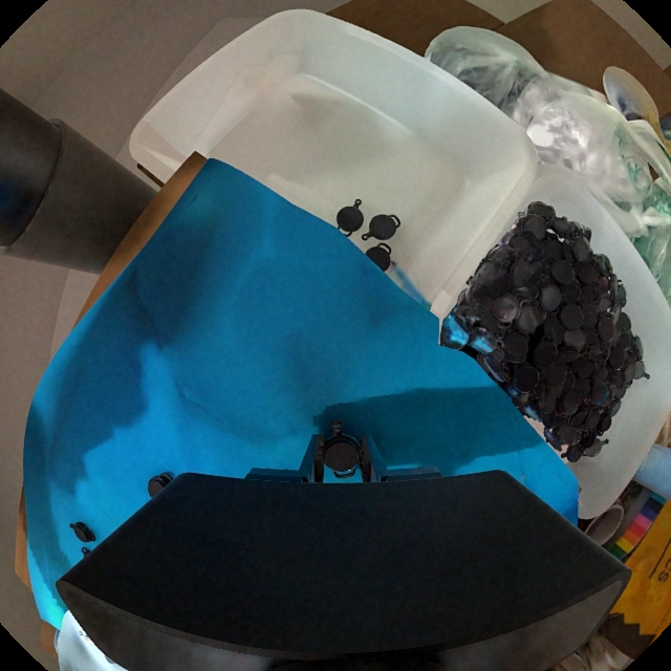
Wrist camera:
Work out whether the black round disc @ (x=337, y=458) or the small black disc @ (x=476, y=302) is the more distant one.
small black disc
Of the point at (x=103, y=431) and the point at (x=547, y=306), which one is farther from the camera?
point at (x=547, y=306)
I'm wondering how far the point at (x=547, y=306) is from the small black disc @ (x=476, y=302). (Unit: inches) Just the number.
3.4
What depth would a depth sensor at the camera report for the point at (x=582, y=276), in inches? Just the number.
8.8
